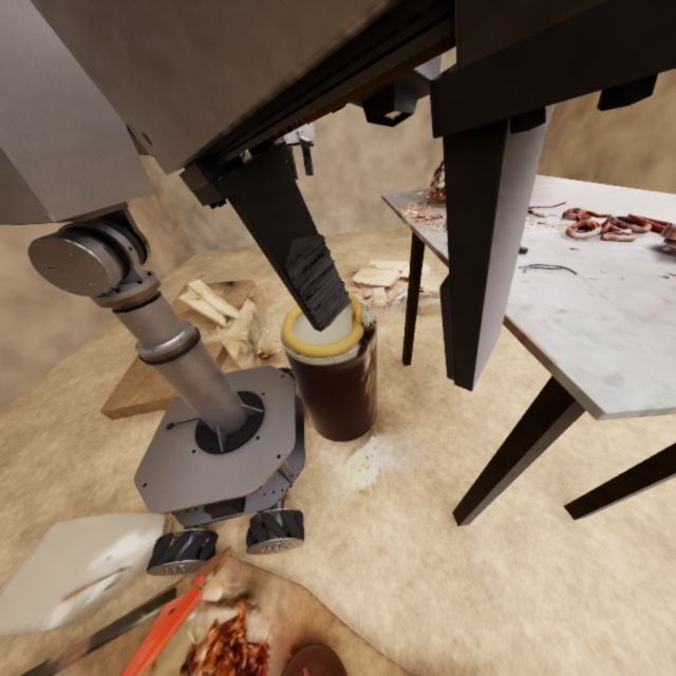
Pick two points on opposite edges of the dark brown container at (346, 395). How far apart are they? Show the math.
True span ~ 31.8 cm
Edge pixels: (300, 390), (377, 364)
Span in the image = sqrt((377 - 300)**2 + (390 - 364)**2) = 81 px
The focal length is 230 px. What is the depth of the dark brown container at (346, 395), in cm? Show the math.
Depth = focal length * true span / span in the image = 230 * 31.8 / 81 = 90.3 cm
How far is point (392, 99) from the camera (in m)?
0.071
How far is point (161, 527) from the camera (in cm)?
83.1
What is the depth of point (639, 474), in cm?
56.8
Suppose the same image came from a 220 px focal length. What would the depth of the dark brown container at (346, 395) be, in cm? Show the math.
Depth = focal length * true span / span in the image = 220 * 31.8 / 81 = 86.4 cm
